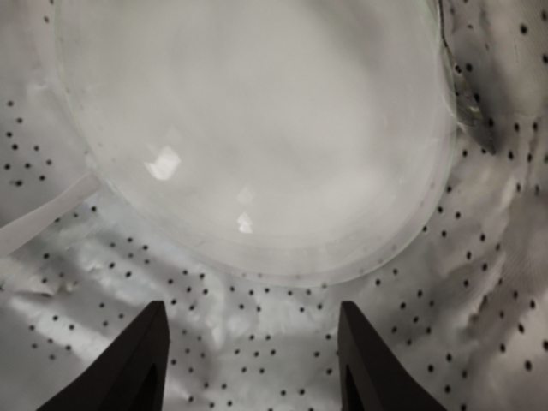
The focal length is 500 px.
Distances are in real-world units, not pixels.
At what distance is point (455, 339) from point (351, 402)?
170 millimetres

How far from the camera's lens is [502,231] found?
0.794 ft

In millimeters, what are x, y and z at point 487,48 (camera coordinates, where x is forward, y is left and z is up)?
(228, -97, 71)

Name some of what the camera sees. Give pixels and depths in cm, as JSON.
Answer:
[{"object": "glass plate", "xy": [56, 41], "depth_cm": 28.6}]

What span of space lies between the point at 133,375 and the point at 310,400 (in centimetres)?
25.1

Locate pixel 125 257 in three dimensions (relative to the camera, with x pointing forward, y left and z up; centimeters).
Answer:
(40.7, 12.0, -4.2)

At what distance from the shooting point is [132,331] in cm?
10.7

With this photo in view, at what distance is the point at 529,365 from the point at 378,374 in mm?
153

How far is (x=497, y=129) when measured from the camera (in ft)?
0.78

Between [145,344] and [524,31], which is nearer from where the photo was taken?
[145,344]

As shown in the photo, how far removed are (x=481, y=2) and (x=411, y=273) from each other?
0.16 metres

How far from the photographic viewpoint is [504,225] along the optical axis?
0.787ft

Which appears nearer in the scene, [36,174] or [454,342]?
[454,342]

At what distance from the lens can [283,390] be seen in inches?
13.32

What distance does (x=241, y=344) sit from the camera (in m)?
0.38

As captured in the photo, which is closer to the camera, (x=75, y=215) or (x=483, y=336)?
(x=483, y=336)

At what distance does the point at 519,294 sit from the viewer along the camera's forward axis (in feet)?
0.72

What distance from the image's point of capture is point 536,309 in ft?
0.68
